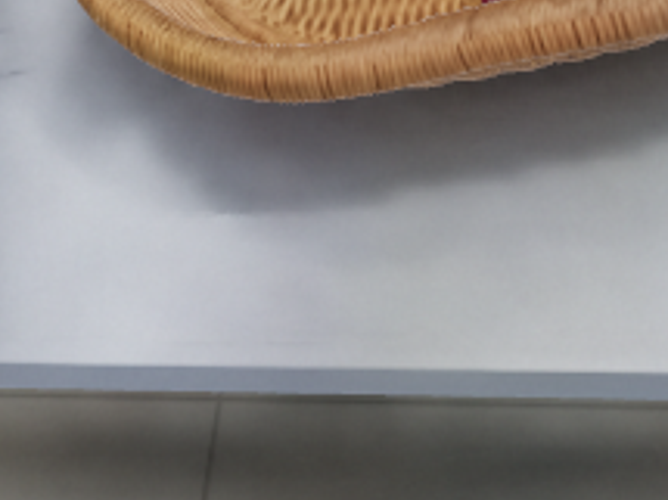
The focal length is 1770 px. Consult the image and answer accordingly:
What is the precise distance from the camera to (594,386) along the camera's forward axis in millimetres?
625

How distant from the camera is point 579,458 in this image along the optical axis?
1.189 meters

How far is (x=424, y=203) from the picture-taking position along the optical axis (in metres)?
0.660

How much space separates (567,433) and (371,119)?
56.4 centimetres

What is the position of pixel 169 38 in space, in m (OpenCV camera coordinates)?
(-0.059, -0.076, 0.639)

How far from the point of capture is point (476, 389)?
0.640 meters

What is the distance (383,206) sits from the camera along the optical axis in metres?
0.663

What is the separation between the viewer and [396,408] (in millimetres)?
1236

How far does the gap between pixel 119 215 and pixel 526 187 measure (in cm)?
15.9

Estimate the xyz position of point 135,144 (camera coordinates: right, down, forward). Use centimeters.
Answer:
(-7.8, -4.2, 70.2)

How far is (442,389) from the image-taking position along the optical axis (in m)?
0.644

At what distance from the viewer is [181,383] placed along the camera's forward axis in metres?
0.668

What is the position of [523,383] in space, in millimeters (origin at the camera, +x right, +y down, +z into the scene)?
(68, 48, 630)

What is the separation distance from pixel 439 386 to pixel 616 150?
0.359 ft

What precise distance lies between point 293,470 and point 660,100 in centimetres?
63.1

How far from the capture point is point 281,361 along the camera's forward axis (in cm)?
64.4
